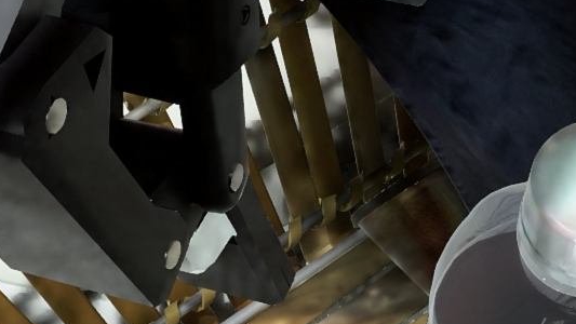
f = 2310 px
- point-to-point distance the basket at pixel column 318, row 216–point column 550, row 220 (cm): 20.3
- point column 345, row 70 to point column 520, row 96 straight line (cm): 7.5
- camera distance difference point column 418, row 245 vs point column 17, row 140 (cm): 31.6
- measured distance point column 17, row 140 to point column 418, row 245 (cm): 32.4
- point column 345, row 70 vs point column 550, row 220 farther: point column 345, row 70
